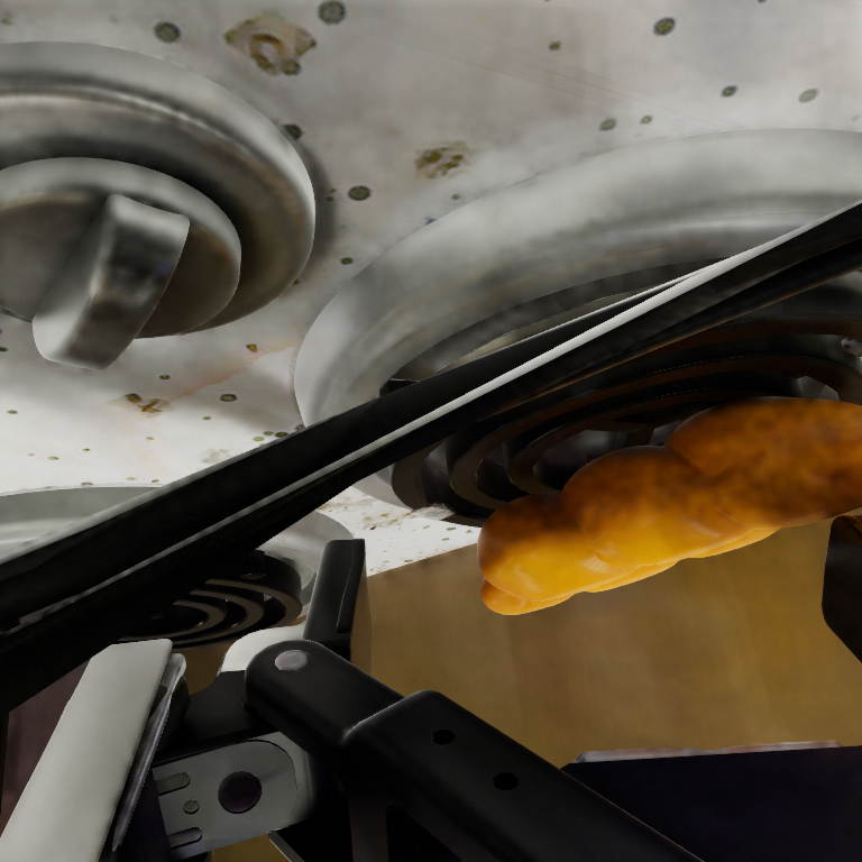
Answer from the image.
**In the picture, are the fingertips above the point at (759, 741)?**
Yes

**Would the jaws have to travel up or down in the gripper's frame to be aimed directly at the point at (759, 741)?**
Down

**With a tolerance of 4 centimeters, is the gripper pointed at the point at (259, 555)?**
No

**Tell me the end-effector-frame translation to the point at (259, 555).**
Left by 7.6 centimeters, down by 2.9 centimeters, forward by 5.3 centimeters

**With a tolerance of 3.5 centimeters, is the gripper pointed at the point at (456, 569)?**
No

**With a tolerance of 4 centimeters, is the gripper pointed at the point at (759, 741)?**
No

